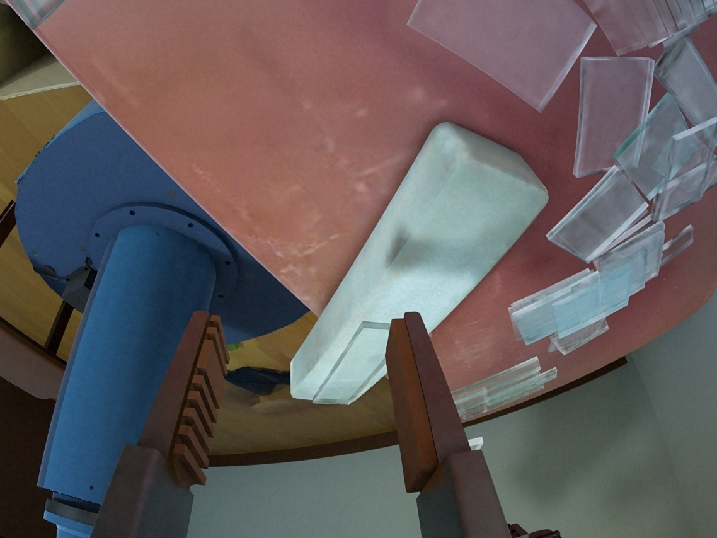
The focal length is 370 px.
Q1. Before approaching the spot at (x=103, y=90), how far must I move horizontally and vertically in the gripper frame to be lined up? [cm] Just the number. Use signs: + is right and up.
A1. -7.5, 5.4

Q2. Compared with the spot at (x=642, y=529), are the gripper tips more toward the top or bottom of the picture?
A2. Top.

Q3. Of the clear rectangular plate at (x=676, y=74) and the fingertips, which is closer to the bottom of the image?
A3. The fingertips.

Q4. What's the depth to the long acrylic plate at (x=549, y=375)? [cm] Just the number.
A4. 29.5

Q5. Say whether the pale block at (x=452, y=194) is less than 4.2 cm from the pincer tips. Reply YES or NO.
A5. NO.

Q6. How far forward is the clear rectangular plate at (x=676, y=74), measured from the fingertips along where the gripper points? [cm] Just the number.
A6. 5.6

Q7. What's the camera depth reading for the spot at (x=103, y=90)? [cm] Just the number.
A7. 11.2

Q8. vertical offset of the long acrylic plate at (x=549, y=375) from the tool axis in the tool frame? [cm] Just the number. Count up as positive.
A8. -20.3

